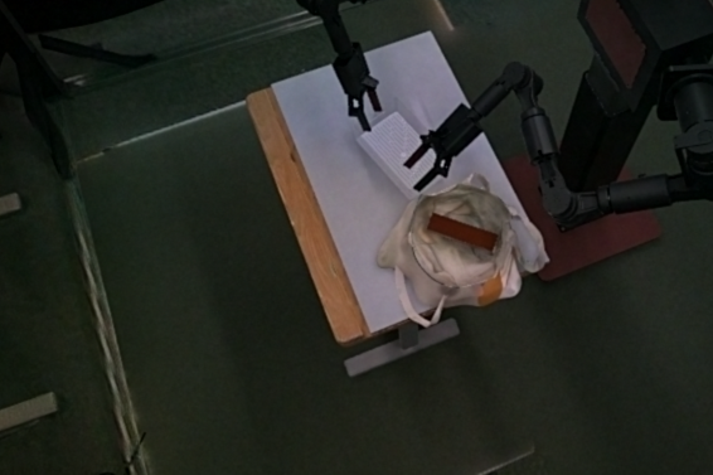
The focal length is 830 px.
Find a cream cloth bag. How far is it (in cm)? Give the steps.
Position in the image: (422, 255)
Opposite edges: (426, 194), (490, 303)
Size in pixels = sqrt((490 - 426)^2 + (303 - 194)^2) = 126 px
Physical size: about 32.2 cm
Distance from the camera = focal length * physical size / size in pixels = 830 * 32.2 / 126 = 212.1 cm
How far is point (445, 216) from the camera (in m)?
2.193
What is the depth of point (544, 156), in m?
1.877
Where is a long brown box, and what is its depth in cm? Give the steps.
Position in the image: (470, 232)
Opposite edges: (429, 221), (496, 244)
Size in pixels = sqrt((496 - 429)^2 + (244 - 221)^2) = 71 px
Physical size: about 18.3 cm
Distance from the camera = focal length * physical size / size in pixels = 830 * 18.3 / 71 = 213.9 cm
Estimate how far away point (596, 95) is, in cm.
222.4
